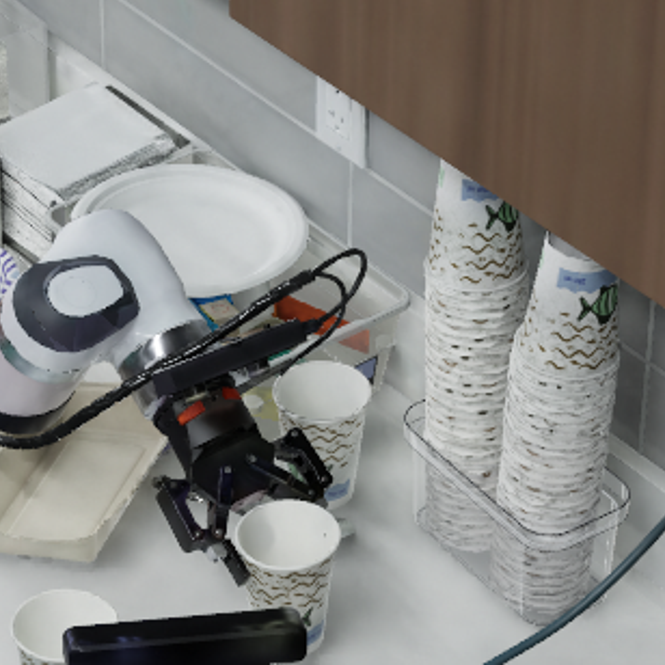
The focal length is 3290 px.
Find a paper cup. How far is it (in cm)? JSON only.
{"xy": [303, 562], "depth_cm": 280.4}
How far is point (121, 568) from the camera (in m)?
2.905
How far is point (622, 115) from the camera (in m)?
2.129
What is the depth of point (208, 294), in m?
3.036
